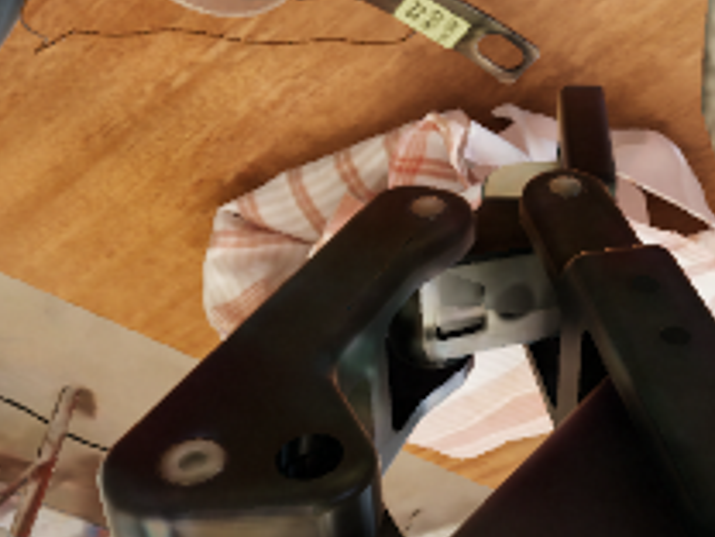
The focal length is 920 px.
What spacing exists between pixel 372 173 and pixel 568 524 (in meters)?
0.35

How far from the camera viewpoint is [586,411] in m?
0.09

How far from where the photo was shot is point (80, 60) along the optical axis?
418 mm

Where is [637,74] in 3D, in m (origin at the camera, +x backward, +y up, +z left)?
(-0.378, 0.083, -0.119)

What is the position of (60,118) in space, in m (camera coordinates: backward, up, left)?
(-0.449, 0.068, 0.129)

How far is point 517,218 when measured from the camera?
0.13m

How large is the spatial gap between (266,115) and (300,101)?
0.02m

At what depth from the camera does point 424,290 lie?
12.0cm

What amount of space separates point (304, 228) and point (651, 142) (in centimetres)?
16.8

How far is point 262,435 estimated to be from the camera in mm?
88

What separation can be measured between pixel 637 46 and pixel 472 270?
0.926 feet

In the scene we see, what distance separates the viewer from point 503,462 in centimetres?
68.6

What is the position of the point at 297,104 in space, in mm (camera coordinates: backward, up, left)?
(-421, 73, 25)

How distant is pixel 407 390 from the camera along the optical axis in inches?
4.91

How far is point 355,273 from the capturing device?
10.8 cm

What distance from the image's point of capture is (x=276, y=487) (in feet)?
0.27
